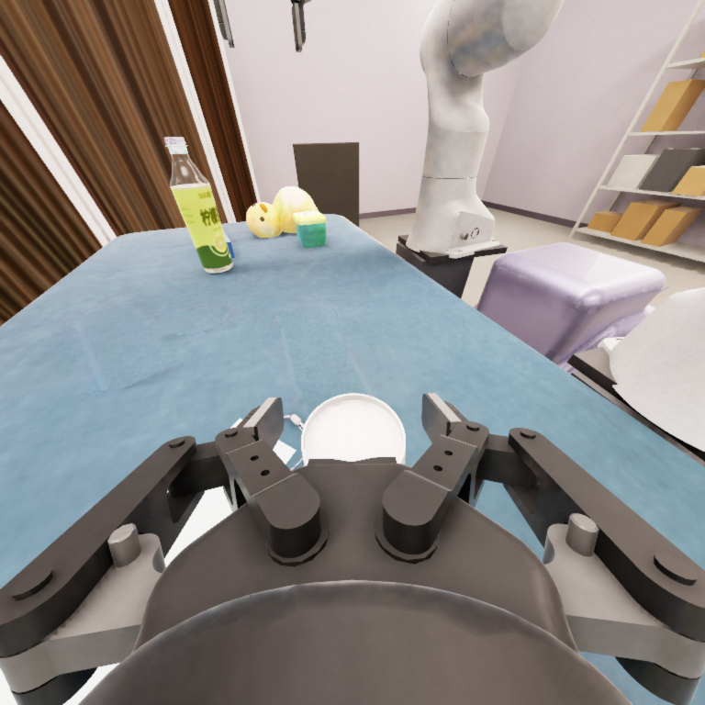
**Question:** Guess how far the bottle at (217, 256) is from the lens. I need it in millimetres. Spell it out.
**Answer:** four hundred seventy-five millimetres

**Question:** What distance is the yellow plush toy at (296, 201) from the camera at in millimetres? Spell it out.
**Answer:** six hundred forty-eight millimetres

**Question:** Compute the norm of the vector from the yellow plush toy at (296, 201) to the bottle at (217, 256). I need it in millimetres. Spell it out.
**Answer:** three hundred four millimetres

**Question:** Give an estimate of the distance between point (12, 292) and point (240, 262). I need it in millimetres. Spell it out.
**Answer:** eight hundred twenty-three millimetres

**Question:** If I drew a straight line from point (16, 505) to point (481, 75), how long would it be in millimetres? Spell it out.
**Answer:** eight hundred nineteen millimetres

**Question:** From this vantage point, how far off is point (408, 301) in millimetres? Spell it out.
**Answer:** four hundred millimetres

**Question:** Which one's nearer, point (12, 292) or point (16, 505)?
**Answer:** point (16, 505)

